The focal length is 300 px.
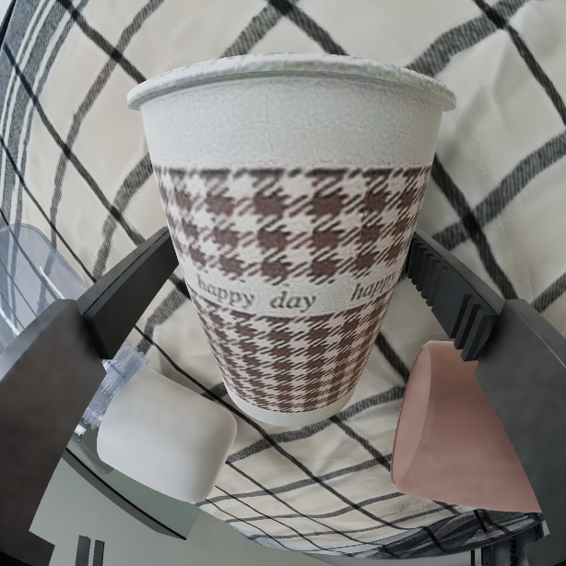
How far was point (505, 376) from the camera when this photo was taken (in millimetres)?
43

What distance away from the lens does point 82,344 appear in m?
0.049

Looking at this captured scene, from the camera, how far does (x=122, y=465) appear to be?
11.8 cm

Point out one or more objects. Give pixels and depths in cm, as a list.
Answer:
- checked paper cup (289, 143): 3.6 cm
- white bottle cap (165, 442): 12.1 cm

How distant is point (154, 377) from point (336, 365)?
12.4cm

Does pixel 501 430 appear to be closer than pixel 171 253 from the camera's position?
Yes

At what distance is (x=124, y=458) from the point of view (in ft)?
0.383

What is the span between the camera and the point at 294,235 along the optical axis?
0.147 feet

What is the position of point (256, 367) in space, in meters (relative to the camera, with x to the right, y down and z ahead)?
(-0.006, 0.020, 0.068)

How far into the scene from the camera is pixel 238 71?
0.095 feet

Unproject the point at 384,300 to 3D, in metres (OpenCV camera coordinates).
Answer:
(0.023, 0.004, 0.064)

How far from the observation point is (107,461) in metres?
0.121

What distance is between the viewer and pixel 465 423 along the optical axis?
0.214 ft

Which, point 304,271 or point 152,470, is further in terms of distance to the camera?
point 152,470

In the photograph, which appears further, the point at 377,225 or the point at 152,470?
the point at 152,470

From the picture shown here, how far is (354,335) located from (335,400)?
0.029m

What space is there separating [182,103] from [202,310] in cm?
4.5
